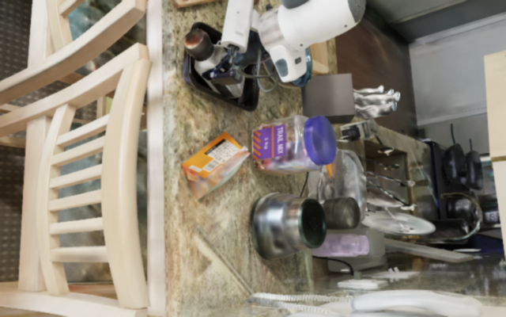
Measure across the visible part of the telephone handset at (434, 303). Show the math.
True size ≈ 20.2 cm
Edge pixels: (353, 298), (482, 306)
Size in pixels = √((482 - 353)² + (306 - 298)²) = 129 px
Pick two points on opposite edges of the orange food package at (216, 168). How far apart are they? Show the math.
True size ≈ 8.8 cm
Edge pixels: (202, 148), (226, 181)
Size in pixels = √((226 - 202)² + (181 - 148)²) = 41 px
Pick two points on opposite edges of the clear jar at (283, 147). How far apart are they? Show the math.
True size ≈ 13.7 cm
Edge pixels: (277, 119), (289, 174)
Size in pixels = √((289 - 277)² + (174 - 119)²) = 56 px
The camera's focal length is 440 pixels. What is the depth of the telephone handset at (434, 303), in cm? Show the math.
Depth = focal length · true size / size in pixels = 440 · 20.2 / 129 = 68.9 cm
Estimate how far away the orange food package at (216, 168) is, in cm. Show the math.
Depth = focal length · true size / size in pixels = 440 · 8.8 / 41 = 94.4 cm
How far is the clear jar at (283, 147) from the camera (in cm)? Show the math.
Depth = focal length · true size / size in pixels = 440 · 13.7 / 56 = 107.6 cm
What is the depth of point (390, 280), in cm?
127.5
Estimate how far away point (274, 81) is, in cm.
115.9
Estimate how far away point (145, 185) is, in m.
1.206
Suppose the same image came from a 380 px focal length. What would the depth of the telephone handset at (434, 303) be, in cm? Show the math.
Depth = focal length · true size / size in pixels = 380 · 20.2 / 129 = 59.5 cm
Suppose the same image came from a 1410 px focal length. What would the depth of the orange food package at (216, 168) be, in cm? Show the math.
Depth = focal length · true size / size in pixels = 1410 · 8.8 / 41 = 302.6 cm
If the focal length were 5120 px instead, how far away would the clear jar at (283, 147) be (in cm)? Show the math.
Depth = focal length · true size / size in pixels = 5120 · 13.7 / 56 = 1252.6 cm
